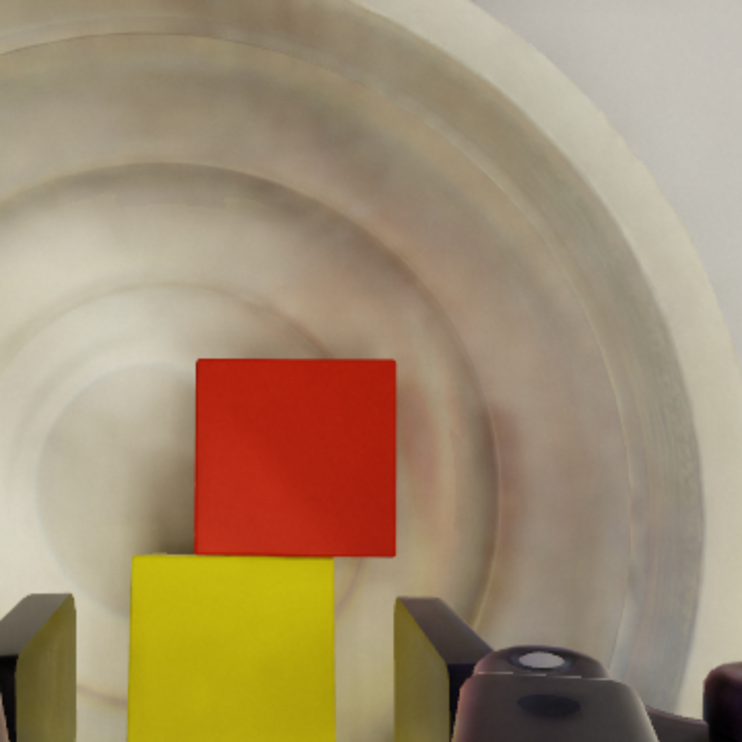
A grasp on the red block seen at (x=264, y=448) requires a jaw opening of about 2.9cm.
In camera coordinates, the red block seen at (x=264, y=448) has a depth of 14.5cm.
